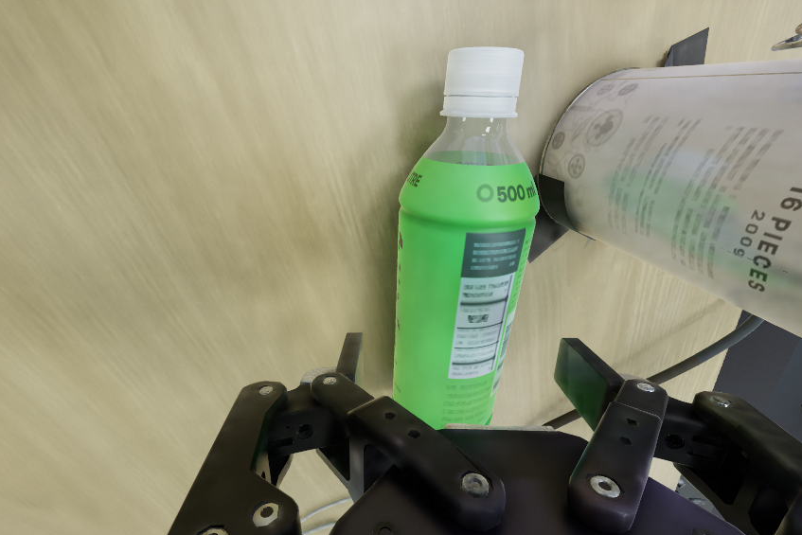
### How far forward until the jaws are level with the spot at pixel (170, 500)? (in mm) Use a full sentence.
The spot at pixel (170, 500) lies ahead of the gripper tips, along the gripper axis, by 45 millimeters.

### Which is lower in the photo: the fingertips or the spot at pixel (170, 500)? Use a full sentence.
The spot at pixel (170, 500) is lower in the photo.

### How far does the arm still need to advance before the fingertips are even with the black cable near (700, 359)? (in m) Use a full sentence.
In the gripper's forward direction, the gap from the tips to the black cable near (700, 359) measures 0.110 meters.

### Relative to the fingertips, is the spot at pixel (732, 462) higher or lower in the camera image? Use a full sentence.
The spot at pixel (732, 462) is lower in the camera image.

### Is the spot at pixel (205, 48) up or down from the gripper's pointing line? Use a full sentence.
In the tool frame, the vertical direction toward the spot at pixel (205, 48) is up.

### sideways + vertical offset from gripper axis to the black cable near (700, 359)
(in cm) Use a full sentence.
To center the black cable near (700, 359) on the tool axis, the gripper moves 22.3 centimeters right and 7.0 centimeters down.

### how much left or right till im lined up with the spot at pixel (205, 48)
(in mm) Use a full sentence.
Measured sideways from the fingers, the position of the spot at pixel (205, 48) is 108 millimeters left.

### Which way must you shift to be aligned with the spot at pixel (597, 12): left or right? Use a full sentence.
Measured against the claw, the spot at pixel (597, 12) lies right.

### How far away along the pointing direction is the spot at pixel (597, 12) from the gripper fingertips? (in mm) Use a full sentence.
Projected onto the approach axis, the distance from the fingertips to the spot at pixel (597, 12) comes to 62 millimeters.

